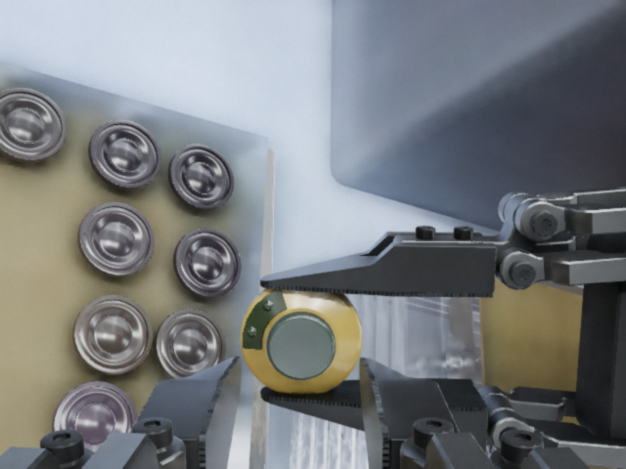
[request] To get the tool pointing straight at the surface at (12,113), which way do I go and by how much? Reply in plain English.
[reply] 0.12 meters to the left and 0.06 meters up to line up with the surface at (12,113).
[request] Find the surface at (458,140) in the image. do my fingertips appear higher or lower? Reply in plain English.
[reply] In the image, the fingertips appear lower than the surface at (458,140).
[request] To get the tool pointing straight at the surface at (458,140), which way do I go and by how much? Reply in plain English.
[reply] 0.08 meters to the right and 0.05 meters up to line up with the surface at (458,140).
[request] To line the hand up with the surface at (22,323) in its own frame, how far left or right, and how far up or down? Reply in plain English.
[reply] The sideways and vertical offset from the gripper's axis to the surface at (22,323) is 0.11 meters to the left and 0.02 meters down.
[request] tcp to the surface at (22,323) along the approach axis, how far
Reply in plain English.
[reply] 0.11 meters forward.
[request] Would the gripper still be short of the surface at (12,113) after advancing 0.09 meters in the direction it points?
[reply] Yes
